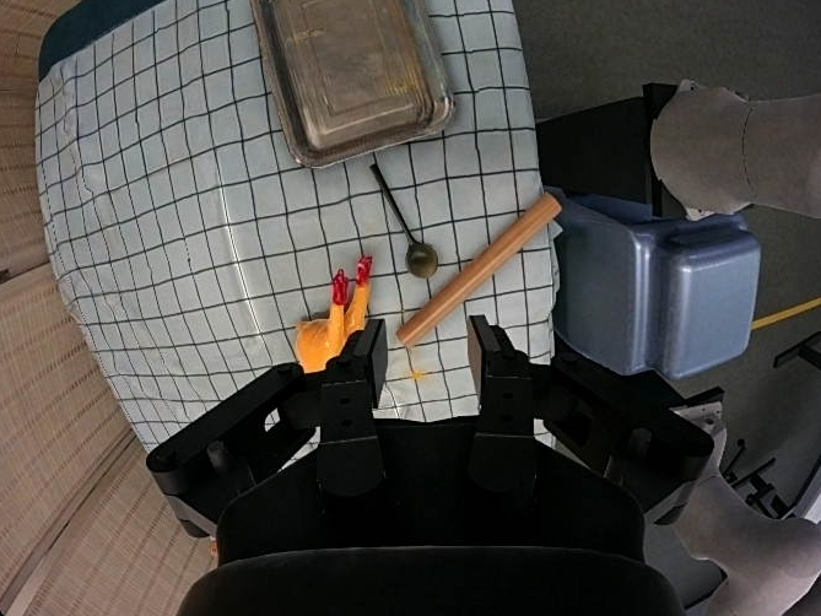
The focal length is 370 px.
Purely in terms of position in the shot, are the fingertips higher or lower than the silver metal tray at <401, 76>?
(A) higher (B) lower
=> B
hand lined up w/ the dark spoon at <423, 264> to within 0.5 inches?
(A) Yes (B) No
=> B
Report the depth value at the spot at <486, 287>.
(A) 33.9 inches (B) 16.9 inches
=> B
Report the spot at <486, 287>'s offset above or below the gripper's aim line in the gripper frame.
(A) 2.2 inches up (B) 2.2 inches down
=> B
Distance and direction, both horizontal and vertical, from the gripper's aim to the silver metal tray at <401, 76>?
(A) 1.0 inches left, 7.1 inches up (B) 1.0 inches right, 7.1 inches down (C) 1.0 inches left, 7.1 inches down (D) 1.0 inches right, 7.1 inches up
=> A
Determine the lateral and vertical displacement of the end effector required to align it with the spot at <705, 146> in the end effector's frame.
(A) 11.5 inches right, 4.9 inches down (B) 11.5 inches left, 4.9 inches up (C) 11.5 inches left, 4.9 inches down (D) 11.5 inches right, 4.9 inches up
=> D
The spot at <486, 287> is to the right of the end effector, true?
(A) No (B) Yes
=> B
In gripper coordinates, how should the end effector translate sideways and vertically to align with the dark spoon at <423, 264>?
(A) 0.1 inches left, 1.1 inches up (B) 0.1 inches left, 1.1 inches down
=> B
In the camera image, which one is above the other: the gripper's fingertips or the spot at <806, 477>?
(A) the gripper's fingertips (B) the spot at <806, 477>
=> A
